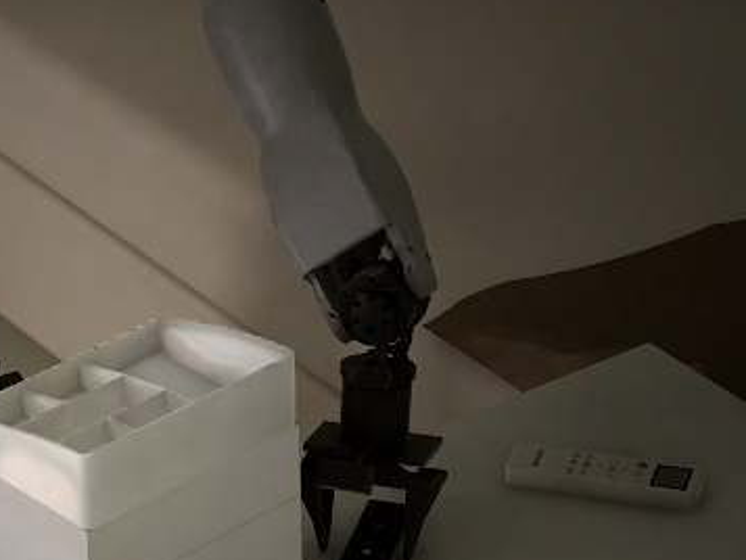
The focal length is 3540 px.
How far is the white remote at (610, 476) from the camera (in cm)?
299.8
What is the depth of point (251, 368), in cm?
275.7
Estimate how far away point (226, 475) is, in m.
2.710
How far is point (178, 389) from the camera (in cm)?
279.0
